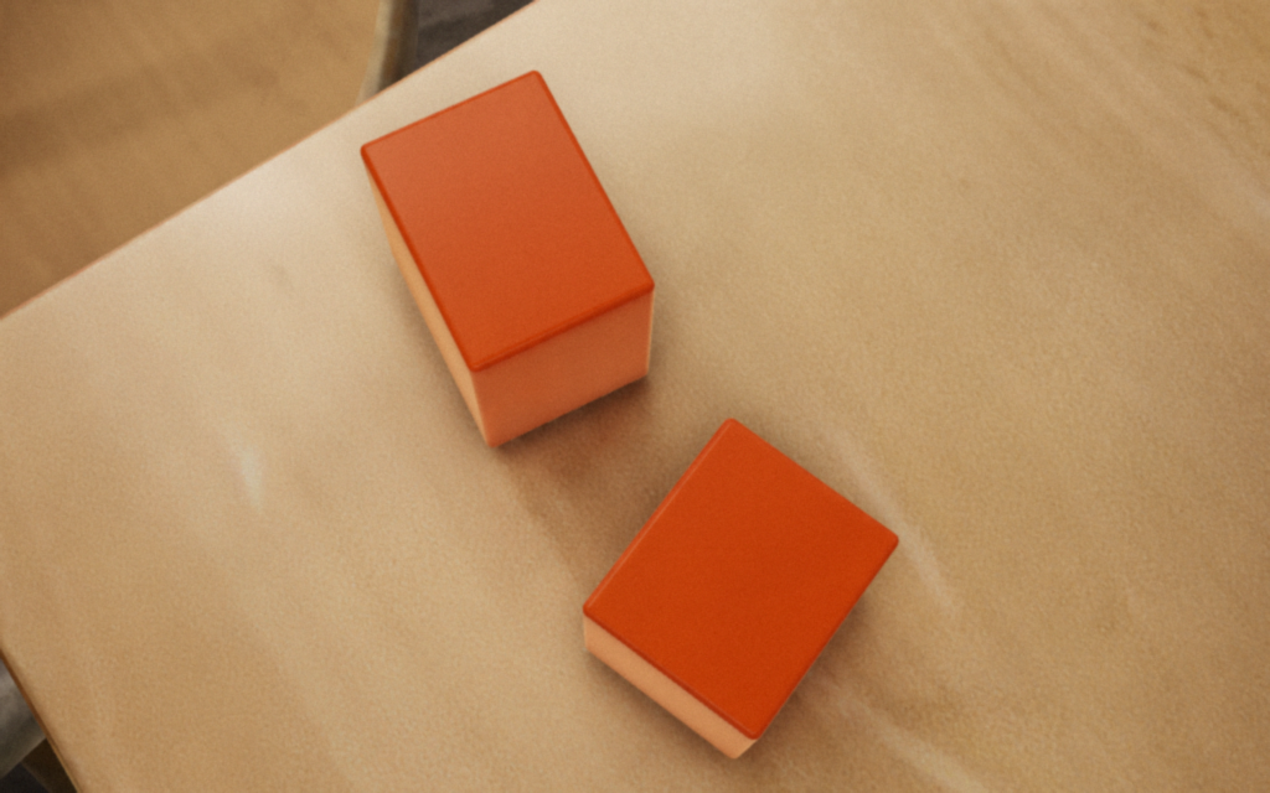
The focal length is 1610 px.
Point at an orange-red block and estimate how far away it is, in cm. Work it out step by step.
Position in the image: (769, 554)
Edges: (644, 525), (820, 651)
Apparent size = √((820 - 644)² + (651 - 525)²) = 216 px
Real size ≈ 2.7 cm
Depth = focal length · real size / apparent size = 1610 · 2.7 / 216 = 20.1 cm
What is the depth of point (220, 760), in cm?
22.8
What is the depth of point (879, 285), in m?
0.25
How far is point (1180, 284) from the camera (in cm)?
25.2
